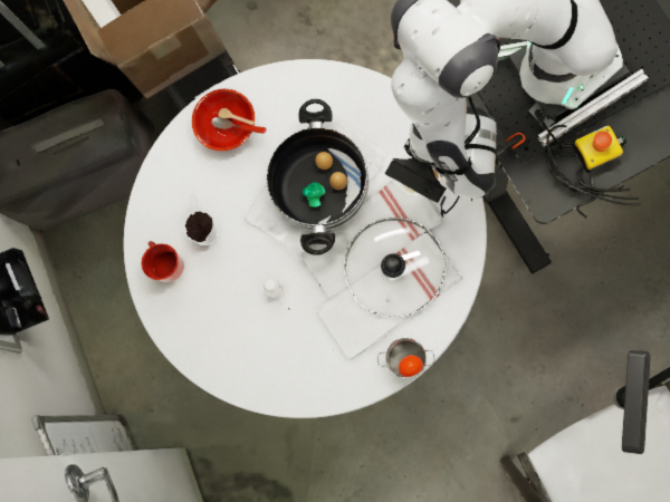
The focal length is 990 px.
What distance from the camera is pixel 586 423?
102.05 inches

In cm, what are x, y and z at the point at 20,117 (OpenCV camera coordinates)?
(-97.2, -41.3, 303.1)

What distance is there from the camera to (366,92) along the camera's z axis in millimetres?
2478

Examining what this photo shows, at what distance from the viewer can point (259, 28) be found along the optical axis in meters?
3.285

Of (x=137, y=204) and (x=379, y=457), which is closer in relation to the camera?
(x=137, y=204)

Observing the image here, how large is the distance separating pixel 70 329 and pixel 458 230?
1.392 meters

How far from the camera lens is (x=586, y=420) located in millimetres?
2593

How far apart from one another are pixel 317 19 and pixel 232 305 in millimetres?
1257

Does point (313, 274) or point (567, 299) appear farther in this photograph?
point (567, 299)

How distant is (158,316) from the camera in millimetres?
2432

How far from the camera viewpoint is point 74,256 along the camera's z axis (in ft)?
10.558

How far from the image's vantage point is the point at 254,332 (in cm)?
239.8

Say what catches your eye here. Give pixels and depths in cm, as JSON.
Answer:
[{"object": "yellow emergency stop box", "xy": [596, 160], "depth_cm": 213.0}, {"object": "black pot", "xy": [297, 155], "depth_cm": 245.8}, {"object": "red bowl", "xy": [220, 98], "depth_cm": 248.2}, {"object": "white towel", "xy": [355, 335], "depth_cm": 236.1}, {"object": "small silver pot", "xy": [400, 353], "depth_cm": 234.8}, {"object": "glass lid", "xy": [388, 271], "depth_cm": 232.9}]

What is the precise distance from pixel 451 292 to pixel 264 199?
518 mm

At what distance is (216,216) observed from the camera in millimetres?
2462

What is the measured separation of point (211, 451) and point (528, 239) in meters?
1.171

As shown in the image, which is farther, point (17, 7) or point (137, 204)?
point (17, 7)

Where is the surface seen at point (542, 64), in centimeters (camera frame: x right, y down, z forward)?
(42.5, -38.4, 202.0)
